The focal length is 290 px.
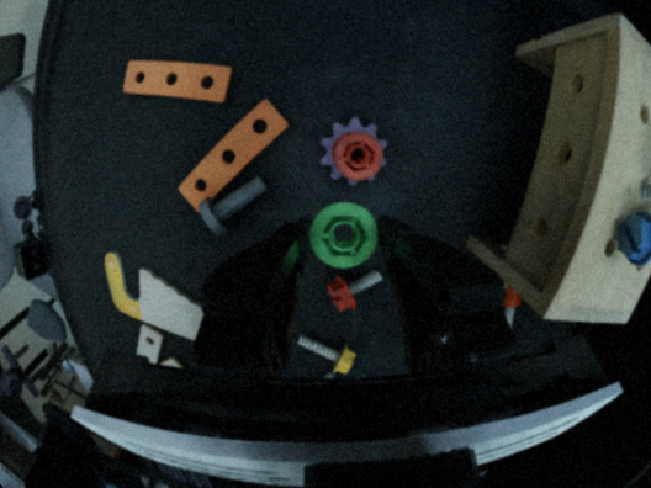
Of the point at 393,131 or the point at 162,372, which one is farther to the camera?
the point at 393,131

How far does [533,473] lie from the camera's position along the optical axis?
31.5 centimetres

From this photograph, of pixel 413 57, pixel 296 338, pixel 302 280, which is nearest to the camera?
pixel 413 57

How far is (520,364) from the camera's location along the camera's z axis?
2.49 inches

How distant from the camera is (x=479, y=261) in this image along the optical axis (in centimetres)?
8.7

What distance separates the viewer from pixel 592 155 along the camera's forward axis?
114 mm

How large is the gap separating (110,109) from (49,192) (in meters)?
0.143

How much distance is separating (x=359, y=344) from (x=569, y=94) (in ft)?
0.981

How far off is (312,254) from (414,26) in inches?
8.69

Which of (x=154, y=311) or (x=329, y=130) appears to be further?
(x=154, y=311)

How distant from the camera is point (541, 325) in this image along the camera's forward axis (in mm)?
300

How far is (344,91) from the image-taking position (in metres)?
0.213

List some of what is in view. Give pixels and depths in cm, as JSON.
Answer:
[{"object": "green nut", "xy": [368, 235], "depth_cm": 14.5}, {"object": "wooden bench", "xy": [615, 105], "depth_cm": 9.2}, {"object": "grey fastener", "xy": [212, 210], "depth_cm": 22.5}, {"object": "red nut", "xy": [375, 160], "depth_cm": 19.8}, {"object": "orange strip", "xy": [253, 144], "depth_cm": 22.2}, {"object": "saw", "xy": [171, 306], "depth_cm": 27.9}]

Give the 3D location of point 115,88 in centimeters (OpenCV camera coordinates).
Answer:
(-20.6, -14.6, 20.5)

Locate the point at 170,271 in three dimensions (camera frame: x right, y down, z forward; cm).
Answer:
(-15.8, 2.9, 27.1)

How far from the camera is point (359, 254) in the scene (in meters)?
0.148

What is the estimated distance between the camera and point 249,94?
0.699 feet

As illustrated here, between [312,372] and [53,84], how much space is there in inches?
17.85
